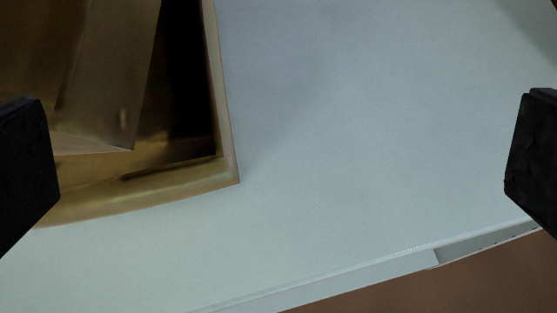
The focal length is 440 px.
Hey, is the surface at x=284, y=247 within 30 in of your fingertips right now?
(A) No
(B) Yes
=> B
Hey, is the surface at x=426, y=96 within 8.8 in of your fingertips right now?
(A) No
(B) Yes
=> A
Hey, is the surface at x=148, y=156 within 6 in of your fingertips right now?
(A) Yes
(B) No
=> B
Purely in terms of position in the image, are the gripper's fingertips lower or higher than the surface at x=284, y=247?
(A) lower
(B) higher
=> B
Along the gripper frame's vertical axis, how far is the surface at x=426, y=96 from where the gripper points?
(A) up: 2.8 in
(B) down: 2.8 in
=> B
